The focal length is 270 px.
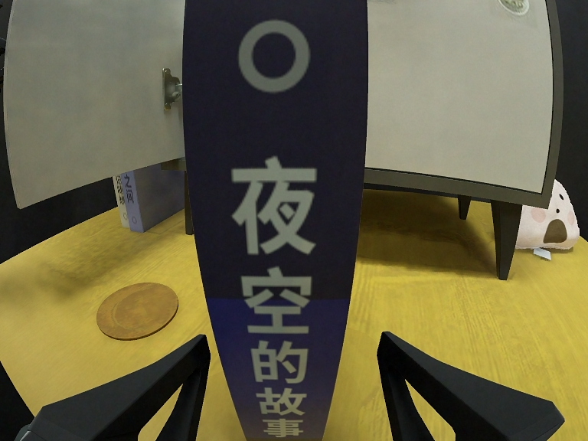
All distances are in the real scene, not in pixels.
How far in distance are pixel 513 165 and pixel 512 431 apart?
1.008ft

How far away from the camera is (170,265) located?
13.59 inches

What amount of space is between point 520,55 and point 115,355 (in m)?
0.52

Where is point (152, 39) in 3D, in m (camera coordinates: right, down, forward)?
(-0.187, -0.239, 0.265)

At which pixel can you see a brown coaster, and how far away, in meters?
(143, 314), 0.242 meters

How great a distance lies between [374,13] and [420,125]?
137 millimetres

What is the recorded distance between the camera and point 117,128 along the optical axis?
0.841ft

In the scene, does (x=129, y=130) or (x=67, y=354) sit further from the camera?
(x=129, y=130)

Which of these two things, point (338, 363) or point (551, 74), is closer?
point (338, 363)

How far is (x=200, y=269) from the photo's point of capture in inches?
2.44

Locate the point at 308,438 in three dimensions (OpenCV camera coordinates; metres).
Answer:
(0.007, 0.103, 0.098)

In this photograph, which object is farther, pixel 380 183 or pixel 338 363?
pixel 380 183

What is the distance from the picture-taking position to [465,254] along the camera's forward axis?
1.219 ft

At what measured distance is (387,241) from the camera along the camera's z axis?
422 mm

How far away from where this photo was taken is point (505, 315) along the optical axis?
23.0cm

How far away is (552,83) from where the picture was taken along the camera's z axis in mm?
176

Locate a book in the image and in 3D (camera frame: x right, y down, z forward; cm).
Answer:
(268,96), at (-0.5, -2.4, 4.8)

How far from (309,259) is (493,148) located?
0.29 m

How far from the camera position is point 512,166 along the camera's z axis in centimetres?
23.1
